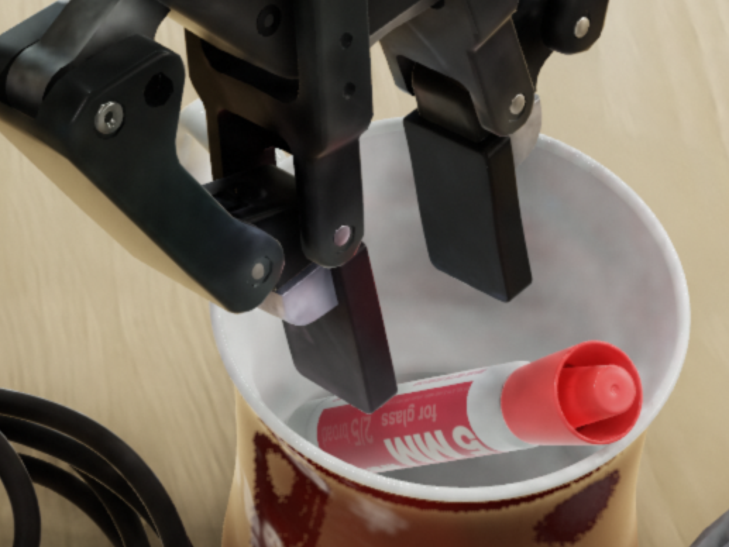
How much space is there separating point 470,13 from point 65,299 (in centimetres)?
19.6

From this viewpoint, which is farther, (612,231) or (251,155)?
(612,231)

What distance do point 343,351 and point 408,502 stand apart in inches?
1.19

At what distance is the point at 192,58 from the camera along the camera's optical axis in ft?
1.309

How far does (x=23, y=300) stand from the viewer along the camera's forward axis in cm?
56.2

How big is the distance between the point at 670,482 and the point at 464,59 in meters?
0.160

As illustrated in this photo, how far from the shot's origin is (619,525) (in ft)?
1.554

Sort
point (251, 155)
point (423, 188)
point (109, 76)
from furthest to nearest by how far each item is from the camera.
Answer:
1. point (423, 188)
2. point (251, 155)
3. point (109, 76)

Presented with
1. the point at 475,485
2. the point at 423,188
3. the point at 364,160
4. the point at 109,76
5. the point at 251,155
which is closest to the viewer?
the point at 109,76

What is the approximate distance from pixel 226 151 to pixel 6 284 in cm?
17.3

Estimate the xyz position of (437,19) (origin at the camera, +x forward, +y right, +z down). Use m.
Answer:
(0.405, 0.013, -0.044)

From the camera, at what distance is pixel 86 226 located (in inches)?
22.72

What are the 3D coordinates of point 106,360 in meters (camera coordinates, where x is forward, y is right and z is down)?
(0.552, -0.061, 0.020)

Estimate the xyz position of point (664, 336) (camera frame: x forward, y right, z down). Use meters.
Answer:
(0.450, 0.058, 0.012)

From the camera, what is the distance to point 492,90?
0.414 meters

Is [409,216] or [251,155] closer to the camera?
[251,155]

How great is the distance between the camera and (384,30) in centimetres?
39.1

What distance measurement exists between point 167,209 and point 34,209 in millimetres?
220

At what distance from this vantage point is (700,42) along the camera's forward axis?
62.0 cm

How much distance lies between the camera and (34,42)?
360mm

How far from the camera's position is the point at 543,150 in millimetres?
474

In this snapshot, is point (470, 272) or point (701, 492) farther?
point (701, 492)

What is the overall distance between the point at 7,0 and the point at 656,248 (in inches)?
9.29
